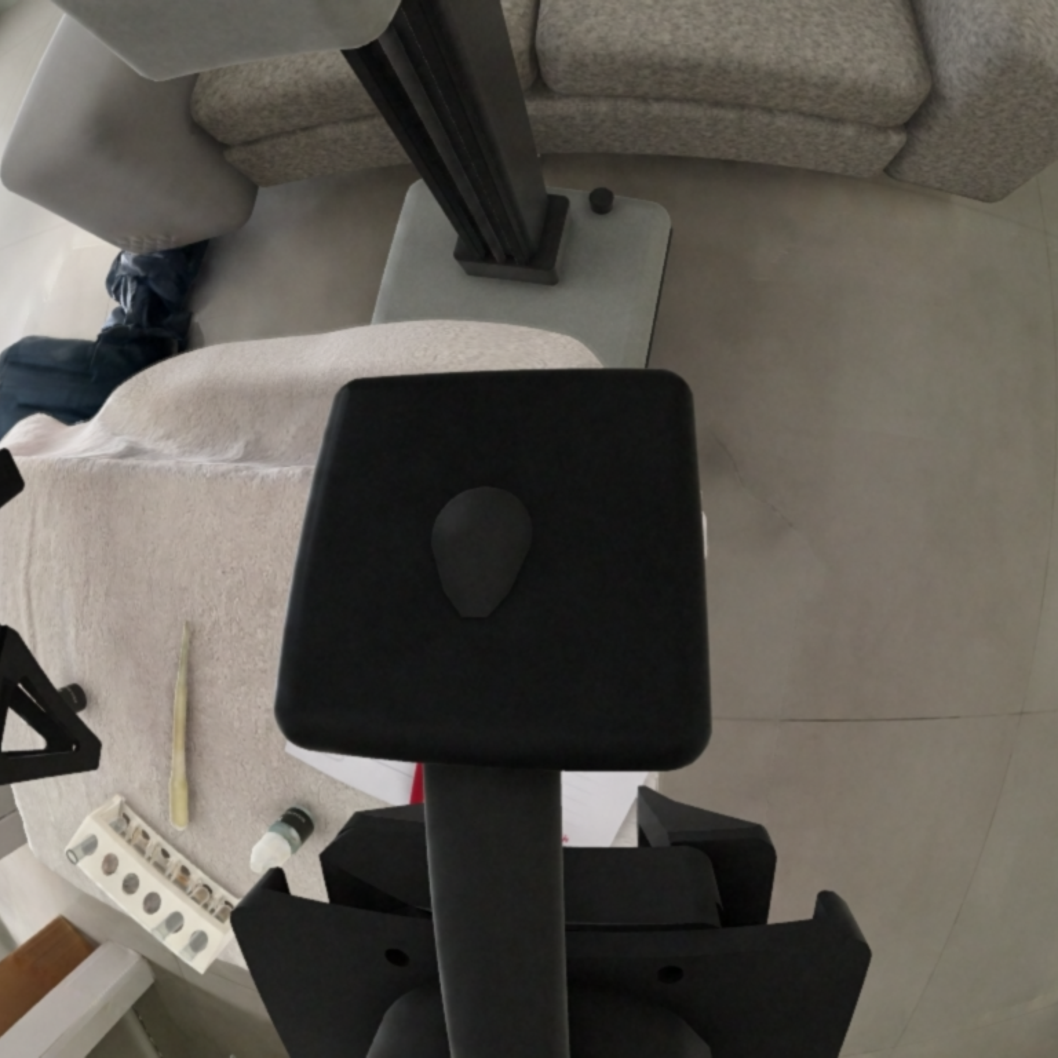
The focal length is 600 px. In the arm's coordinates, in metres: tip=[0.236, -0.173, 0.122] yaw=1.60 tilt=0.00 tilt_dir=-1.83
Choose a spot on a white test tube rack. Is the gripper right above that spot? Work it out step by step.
White test tube rack: pixel (110, 865)
Spot straight below the gripper: (593, 678)
Gap right in the picture ≈ -0.359 m
Gap up in the picture ≈ -0.167 m
Picture right, in the arm's axes = (cos(yaw), sin(yaw)) = (cos(1.60), sin(1.60)) = (-0.029, 1.000)
Picture up, in the arm's axes = (-sin(yaw), cos(yaw)) = (-1.000, -0.029)
Move = gap right × picture right + gap up × picture up = -0.359 × (-0.029, 1.000) + (-0.167) × (-1.000, -0.029) = (0.177, -0.354) m
Target = tip + move = (0.236, -0.173) + (0.177, -0.354) = (0.413, -0.527) m
Distance to move = √(0.177² + (-0.354)²) = 0.396 m
Lined up (within 0.02 m)? 0.396 ≥ 0.02, so no
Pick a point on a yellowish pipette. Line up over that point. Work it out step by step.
Yellowish pipette: pixel (177, 805)
Spot straight below the gripper: (593, 678)
Gap right in the picture ≈ -0.285 m
Gap up in the picture ≈ -0.108 m
Picture right, in the arm's axes = (cos(yaw), sin(yaw)) = (cos(1.60), sin(1.60)) = (-0.029, 1.000)
Picture up, in the arm's axes = (-sin(yaw), cos(yaw)) = (-1.000, -0.029)
Move = gap right × picture right + gap up × picture up = -0.285 × (-0.029, 1.000) + (-0.108) × (-1.000, -0.029) = (0.116, -0.282) m
Target = tip + move = (0.236, -0.173) + (0.116, -0.282) = (0.352, -0.455) m
Distance to move = √(0.116² + (-0.282)²) = 0.305 m
Lined up to begin with (within 0.02 m)? 0.305 ≥ 0.02, so no
